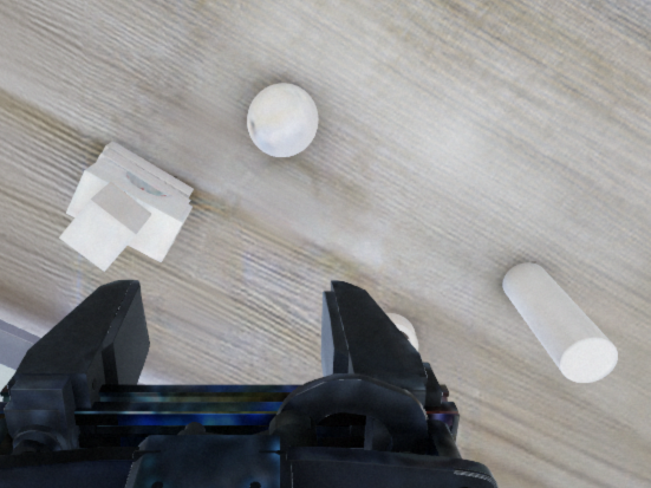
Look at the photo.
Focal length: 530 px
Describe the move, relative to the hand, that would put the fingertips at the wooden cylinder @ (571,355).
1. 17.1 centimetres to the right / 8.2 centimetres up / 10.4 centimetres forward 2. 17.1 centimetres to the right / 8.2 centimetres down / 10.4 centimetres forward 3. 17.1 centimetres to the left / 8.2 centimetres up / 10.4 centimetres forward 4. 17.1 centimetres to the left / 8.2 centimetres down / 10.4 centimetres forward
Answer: 2
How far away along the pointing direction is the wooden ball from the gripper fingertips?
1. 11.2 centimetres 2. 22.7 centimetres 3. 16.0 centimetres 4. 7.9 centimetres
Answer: 3
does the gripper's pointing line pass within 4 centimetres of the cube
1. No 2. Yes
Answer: 1
